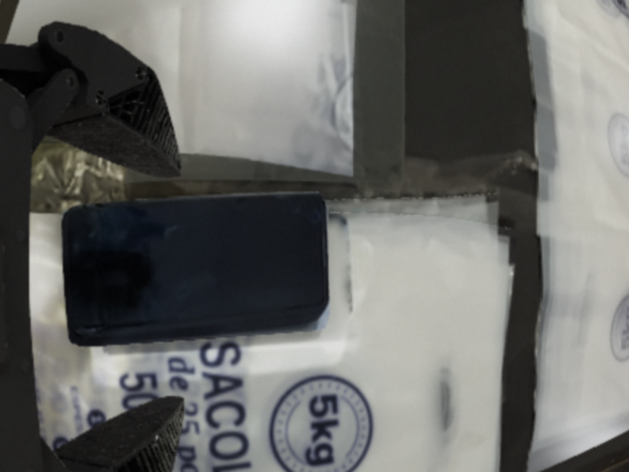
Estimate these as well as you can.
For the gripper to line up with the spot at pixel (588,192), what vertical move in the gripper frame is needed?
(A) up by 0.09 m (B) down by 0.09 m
A
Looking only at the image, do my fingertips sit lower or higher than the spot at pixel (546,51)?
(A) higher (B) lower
B
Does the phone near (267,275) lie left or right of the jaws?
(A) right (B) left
A
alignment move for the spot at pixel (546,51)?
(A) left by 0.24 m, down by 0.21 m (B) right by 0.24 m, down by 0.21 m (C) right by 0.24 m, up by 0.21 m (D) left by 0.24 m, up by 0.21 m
C
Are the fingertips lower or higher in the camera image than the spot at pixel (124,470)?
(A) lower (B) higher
B
